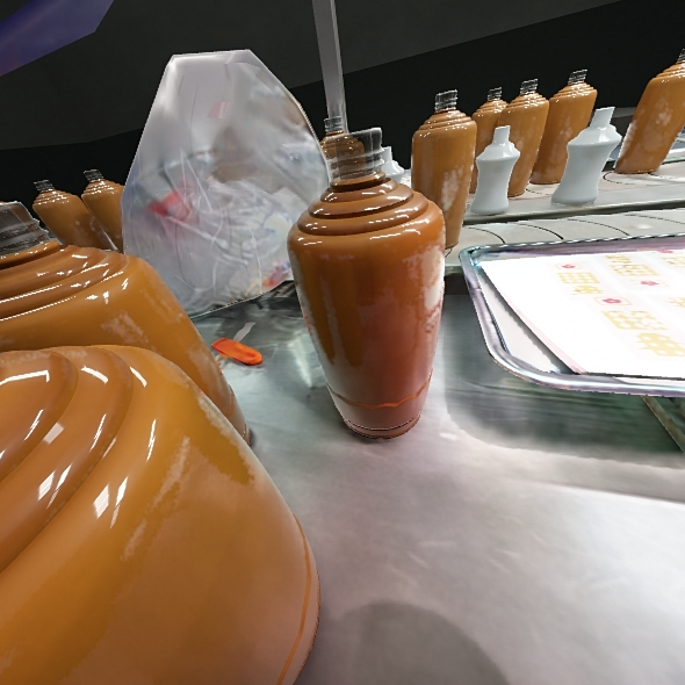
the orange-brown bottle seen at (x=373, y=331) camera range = 5.1 inches
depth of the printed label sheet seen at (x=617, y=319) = 7.8 inches
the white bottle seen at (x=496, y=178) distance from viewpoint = 18.7 inches
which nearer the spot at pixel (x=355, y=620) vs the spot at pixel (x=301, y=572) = the spot at pixel (x=301, y=572)
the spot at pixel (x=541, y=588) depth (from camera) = 5.2 inches
